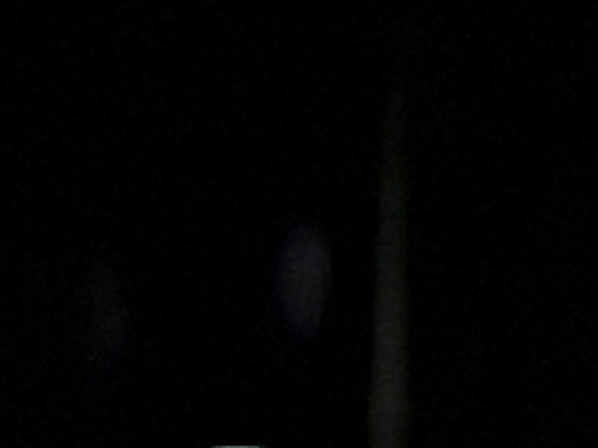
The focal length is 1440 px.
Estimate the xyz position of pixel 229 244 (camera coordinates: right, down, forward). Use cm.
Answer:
(-0.7, 0.2, 15.3)

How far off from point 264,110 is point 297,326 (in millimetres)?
25

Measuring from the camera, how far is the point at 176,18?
0.143 metres

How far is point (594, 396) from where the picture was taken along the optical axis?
0.142 metres

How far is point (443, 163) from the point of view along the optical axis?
0.453 feet

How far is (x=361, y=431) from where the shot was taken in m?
0.154

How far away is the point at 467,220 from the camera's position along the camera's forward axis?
139mm

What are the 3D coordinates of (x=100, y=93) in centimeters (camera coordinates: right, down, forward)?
(-2.0, -1.3, 14.5)

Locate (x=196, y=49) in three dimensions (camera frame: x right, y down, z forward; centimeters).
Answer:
(-1.0, -1.7, 14.4)

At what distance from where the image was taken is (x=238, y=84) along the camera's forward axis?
0.480 ft

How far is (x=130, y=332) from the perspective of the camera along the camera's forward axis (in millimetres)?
157

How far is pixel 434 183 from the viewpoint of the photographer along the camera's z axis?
139 mm

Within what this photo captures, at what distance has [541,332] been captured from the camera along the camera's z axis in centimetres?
14.1
